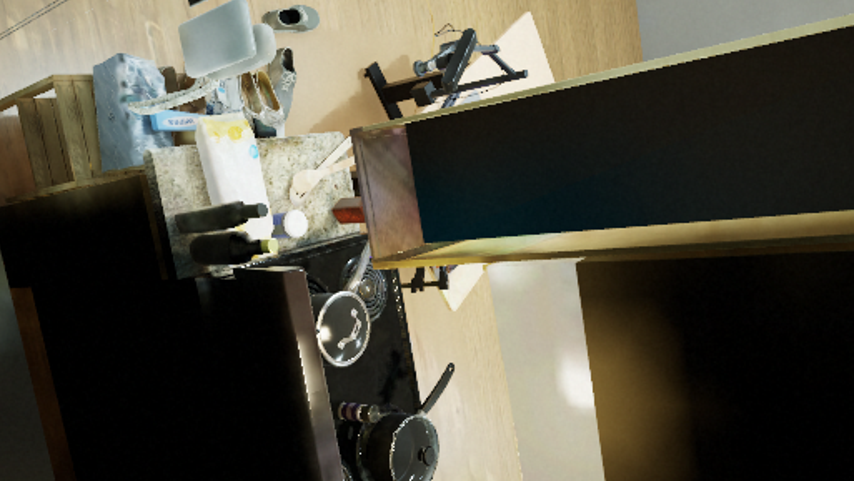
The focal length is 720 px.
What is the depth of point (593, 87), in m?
0.929
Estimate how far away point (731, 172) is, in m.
0.845
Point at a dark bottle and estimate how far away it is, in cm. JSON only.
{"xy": [228, 252], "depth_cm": 151.8}
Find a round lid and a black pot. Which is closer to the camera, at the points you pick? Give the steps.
Round lid: pixel (337, 327), depth ≈ 168.9 cm
Black pot: pixel (385, 436), depth ≈ 189.6 cm
Comparison: 168.9 < 189.6
Closer to the camera: round lid
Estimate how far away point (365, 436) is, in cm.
199.4
